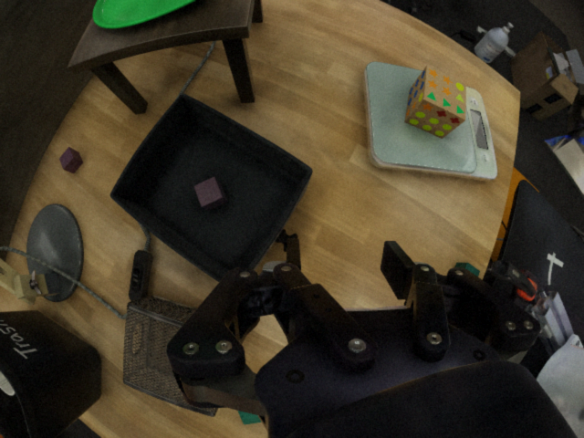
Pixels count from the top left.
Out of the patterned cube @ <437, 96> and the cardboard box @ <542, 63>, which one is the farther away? The cardboard box is farther.
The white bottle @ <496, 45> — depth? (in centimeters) Close to 99.3 cm.
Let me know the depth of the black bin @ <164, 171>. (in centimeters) Close to 29.2 cm.
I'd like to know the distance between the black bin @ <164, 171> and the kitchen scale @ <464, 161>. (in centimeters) Best guess: 37.7 cm.
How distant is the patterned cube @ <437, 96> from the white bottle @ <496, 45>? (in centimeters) Close to 158.1 cm.
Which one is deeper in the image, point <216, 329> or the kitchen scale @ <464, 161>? That would be the kitchen scale @ <464, 161>.
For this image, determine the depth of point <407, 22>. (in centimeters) It's about 34.7 cm away.
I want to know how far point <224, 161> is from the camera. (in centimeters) I'd say 29.5 cm.
